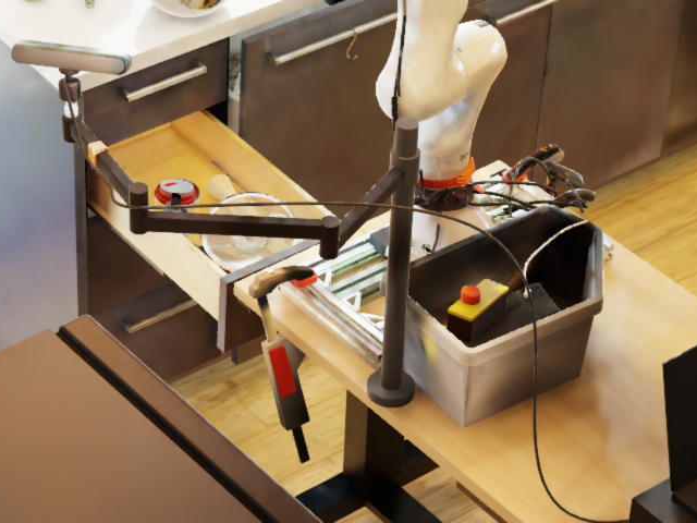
* **the point at <557, 87> / the emergency stop box seen at <481, 296> distance:** 1.44 metres
* **the point at <60, 140> / the point at <390, 391> distance:** 0.90 metres
* **the point at <384, 520> / the point at <402, 457> distance:** 0.12 metres
* **the point at <361, 447> / the point at <657, 494> distance:** 1.00 metres
* **depth of the emergency stop box seen at <481, 296>:** 3.81 metres
* **front-most of the point at <402, 457>, the point at <657, 494>:** The point at <657, 494>
